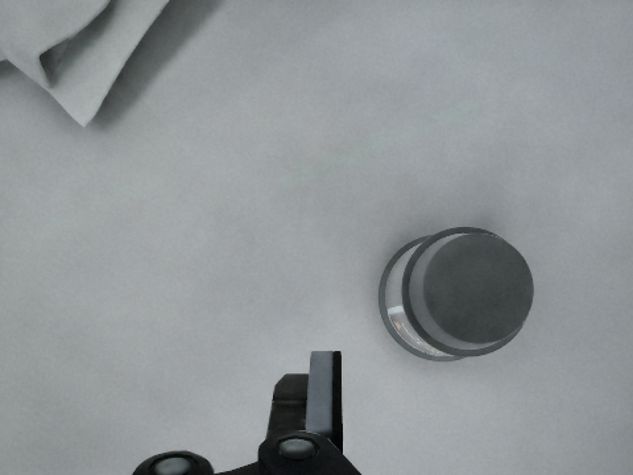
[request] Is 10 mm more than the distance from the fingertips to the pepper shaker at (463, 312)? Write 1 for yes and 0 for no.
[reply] 0
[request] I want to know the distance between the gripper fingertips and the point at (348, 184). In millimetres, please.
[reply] approx. 117 mm
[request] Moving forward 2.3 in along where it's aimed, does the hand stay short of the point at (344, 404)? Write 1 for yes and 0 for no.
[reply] 1
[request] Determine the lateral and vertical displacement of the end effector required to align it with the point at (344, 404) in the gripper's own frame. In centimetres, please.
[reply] left by 2.8 cm, down by 4.8 cm
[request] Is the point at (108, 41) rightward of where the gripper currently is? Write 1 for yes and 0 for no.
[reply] 0
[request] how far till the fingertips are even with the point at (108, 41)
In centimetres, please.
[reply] approx. 10.8 cm
